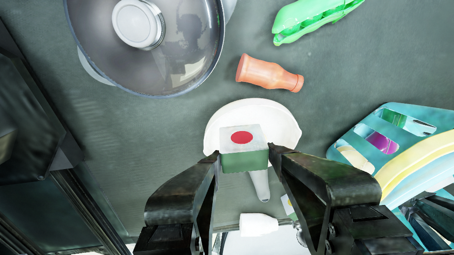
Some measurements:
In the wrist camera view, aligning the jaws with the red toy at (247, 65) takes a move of 10 mm to the right and 55 mm up.
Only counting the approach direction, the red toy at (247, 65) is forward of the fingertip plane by 73 mm.
